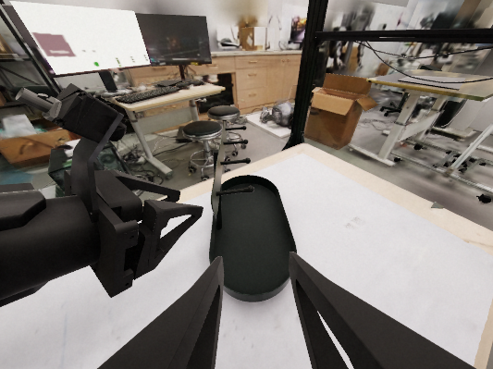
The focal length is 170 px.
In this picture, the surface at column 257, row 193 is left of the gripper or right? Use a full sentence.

Measured against the claw, the surface at column 257, row 193 lies right.

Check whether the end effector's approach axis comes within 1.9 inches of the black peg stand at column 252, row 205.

no

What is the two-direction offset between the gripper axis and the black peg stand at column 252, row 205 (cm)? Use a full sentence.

To center the black peg stand at column 252, row 205 on the tool axis, the gripper moves 1.2 centimetres to the right and 11.3 centimetres down.

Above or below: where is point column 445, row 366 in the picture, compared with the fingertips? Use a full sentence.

In the picture, point column 445, row 366 is below the fingertips.

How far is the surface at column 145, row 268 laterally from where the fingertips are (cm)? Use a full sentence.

The left/right displacement of the surface at column 145, row 268 relative to the tool tip is 9.4 centimetres to the left.

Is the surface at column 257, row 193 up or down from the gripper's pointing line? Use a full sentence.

To aim directly at the surface at column 257, row 193, the end effector must shift, in its own frame, down.

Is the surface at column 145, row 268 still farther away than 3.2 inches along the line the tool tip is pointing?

no

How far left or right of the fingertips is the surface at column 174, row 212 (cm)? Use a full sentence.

I need to move sideways to line up with the surface at column 174, row 212, and the move is 7.1 centimetres to the left.

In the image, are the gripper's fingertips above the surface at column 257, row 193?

No.

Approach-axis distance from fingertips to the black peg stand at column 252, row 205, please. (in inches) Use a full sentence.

The fingertips would come level with the black peg stand at column 252, row 205 after a forward move of 11.8 inches.

